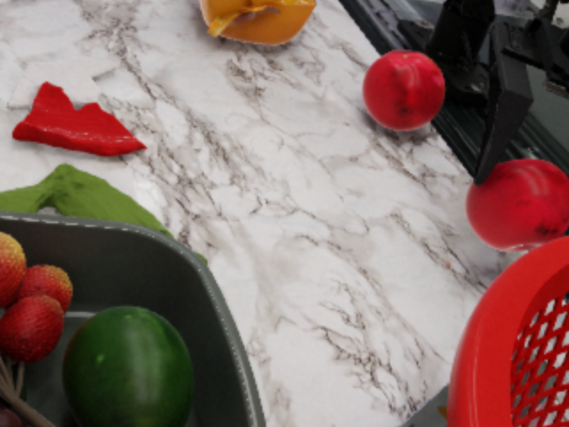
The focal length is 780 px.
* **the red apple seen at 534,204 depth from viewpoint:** 0.56 m
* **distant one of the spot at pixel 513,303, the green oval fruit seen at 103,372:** The green oval fruit seen at 103,372
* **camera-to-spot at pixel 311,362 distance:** 0.50 m
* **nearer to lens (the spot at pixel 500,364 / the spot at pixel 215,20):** The spot at pixel 500,364
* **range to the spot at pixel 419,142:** 0.80 m
